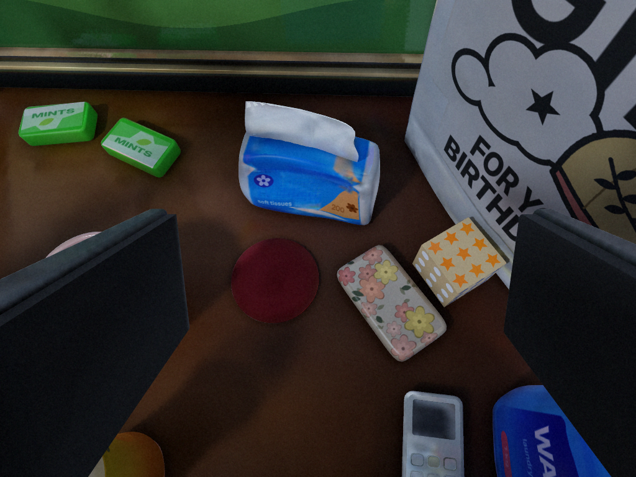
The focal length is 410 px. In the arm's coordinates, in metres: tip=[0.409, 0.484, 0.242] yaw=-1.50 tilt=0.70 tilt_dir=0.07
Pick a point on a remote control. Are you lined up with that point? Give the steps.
Remote control: pixel (432, 427)
Spot straight below the gripper: (339, 377)
Offset right in the image ≈ 0.079 m
Offset up in the image ≈ -0.040 m
Image right, in the arm's axes = (cos(yaw), sin(yaw)) = (cos(-1.50), sin(-1.50)) = (0.071, -0.997)
Image up, in the arm's axes = (-sin(yaw), cos(yaw)) = (0.997, 0.071)
Move = offset right × image right + offset up × image up = 0.079 × (0.071, -0.997) + (-0.040) × (0.997, 0.071) = (-0.034, -0.082) m
New position = tip + move = (0.409, 0.484) + (-0.034, -0.082) = (0.375, 0.402) m
Length of the move = √((-0.034)² + (-0.082)²) = 0.089 m
Lined up (within 0.02 m)? 0.089 ≥ 0.02, so no
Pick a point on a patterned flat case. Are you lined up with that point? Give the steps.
Patterned flat case: pixel (389, 307)
Spot straight below the gripper: (339, 377)
Offset right in the image ≈ 0.048 m
Offset up in the image ≈ 0.065 m
Image right, in the arm's axes = (cos(yaw), sin(yaw)) = (cos(-1.50), sin(-1.50)) = (0.071, -0.997)
Image up, in the arm's axes = (-sin(yaw), cos(yaw)) = (0.997, 0.071)
Move = offset right × image right + offset up × image up = 0.048 × (0.071, -0.997) + 0.065 × (0.997, 0.071) = (0.068, -0.043) m
New position = tip + move = (0.409, 0.484) + (0.068, -0.043) = (0.477, 0.441) m
Length of the move = √(0.068² + (-0.043)²) = 0.080 m
Lined up (within 0.02 m)? 0.080 ≥ 0.02, so no
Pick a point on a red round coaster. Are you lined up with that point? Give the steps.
Red round coaster: pixel (289, 284)
Spot straight below the gripper: (339, 377)
Offset right in the image ≈ -0.053 m
Offset up in the image ≈ 0.092 m
Image right, in the arm's axes = (cos(yaw), sin(yaw)) = (cos(-1.50), sin(-1.50)) = (0.071, -0.997)
Image up, in the arm's axes = (-sin(yaw), cos(yaw)) = (0.997, 0.071)
Move = offset right × image right + offset up × image up = -0.053 × (0.071, -0.997) + 0.092 × (0.997, 0.071) = (0.088, 0.059) m
New position = tip + move = (0.409, 0.484) + (0.088, 0.059) = (0.497, 0.543) m
Length of the move = √(0.088² + 0.059²) = 0.106 m
Lined up (within 0.02 m)? 0.106 ≥ 0.02, so no
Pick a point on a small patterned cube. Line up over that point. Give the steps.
Small patterned cube: pixel (458, 274)
Spot straight below the gripper: (339, 377)
Offset right in the image ≈ 0.106 m
Offset up in the image ≈ 0.087 m
Image right, in the arm's axes = (cos(yaw), sin(yaw)) = (cos(-1.50), sin(-1.50)) = (0.071, -0.997)
Image up, in the arm's axes = (-sin(yaw), cos(yaw)) = (0.997, 0.071)
Move = offset right × image right + offset up × image up = 0.106 × (0.071, -0.997) + 0.087 × (0.997, 0.071) = (0.094, -0.100) m
New position = tip + move = (0.409, 0.484) + (0.094, -0.100) = (0.503, 0.384) m
Length of the move = √(0.094² + (-0.100)²) = 0.137 m
Lined up already (within 0.02 m)? 0.137 ≥ 0.02, so no
